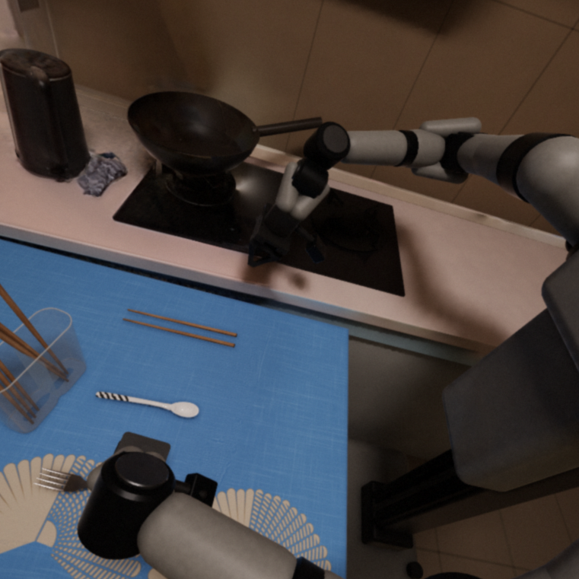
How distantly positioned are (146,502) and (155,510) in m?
0.013

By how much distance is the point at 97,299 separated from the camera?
0.734 metres

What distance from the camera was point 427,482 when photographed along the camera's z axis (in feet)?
2.673

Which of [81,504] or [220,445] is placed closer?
[81,504]

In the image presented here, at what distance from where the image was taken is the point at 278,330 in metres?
0.795

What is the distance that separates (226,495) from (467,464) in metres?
0.380

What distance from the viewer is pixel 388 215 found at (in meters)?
1.127

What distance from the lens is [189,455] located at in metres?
0.585

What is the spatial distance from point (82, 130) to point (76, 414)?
67.0 cm

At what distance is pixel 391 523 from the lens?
0.949 m

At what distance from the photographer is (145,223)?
2.737 ft

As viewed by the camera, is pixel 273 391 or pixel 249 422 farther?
pixel 273 391

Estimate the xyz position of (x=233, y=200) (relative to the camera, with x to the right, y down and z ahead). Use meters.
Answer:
(-0.155, -0.248, 0.979)

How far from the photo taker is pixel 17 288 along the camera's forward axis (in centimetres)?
70.6

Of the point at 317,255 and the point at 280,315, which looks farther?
the point at 280,315

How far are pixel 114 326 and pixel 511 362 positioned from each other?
0.699m

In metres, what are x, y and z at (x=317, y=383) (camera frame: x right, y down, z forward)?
(0.058, 0.194, 0.732)
